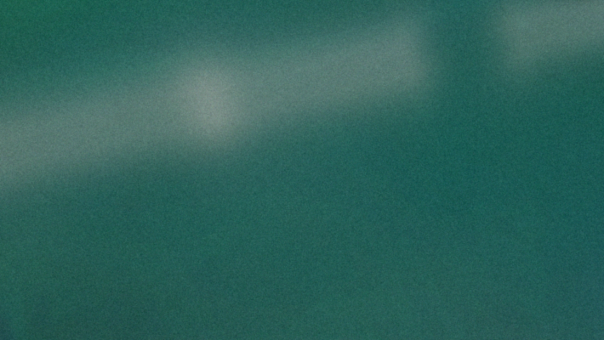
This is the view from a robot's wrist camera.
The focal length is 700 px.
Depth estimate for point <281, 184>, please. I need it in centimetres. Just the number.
17.4

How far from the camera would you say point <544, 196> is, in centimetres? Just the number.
17.0

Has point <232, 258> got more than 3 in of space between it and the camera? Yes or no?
Yes

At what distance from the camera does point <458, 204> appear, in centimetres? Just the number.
17.0

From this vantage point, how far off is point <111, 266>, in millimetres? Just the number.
165

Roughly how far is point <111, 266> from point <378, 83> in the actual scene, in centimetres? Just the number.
8.2

